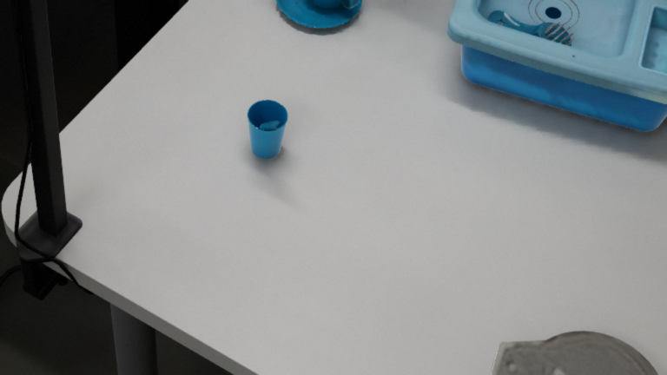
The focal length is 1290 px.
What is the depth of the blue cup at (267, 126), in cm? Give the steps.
True size ≈ 6.2 cm
Endpoints: (267, 100), (267, 158)
Size in the image = 158 − 100 = 58 px
Distance = focal length × true size ÷ size in the image = 1290 × 6.2 ÷ 58 = 137.9 cm
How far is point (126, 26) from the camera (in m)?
1.889
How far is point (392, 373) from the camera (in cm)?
120.2
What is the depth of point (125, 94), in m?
1.376
